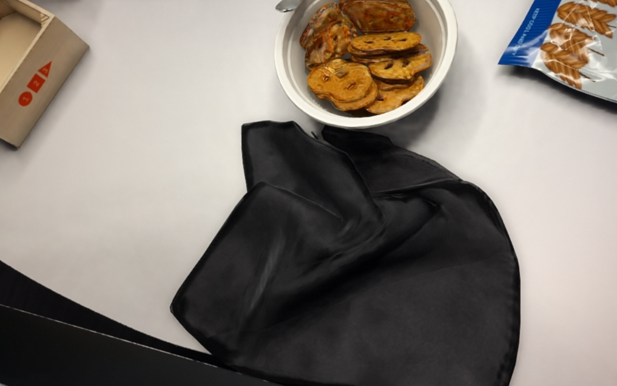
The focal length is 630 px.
### Estimate the distance between the camera and the brown snack at pixel (369, 10). (in mm)
554mm

### how far away is the black cloth at pixel (320, 243) from the camera in this shot
(in mm)
537mm

### is the point at (206, 308) closer than 1000mm to the camera
Answer yes or no.
Yes

### the depth at the point at (144, 146) in mm?
621mm

### How far would I have to move to get from the black cloth at pixel (320, 243) to the point at (264, 12) in a straight line in mm?
249mm

### How far do you reckon the point at (446, 244) is from the brown snack at pixel (369, 10) in mm?
215mm

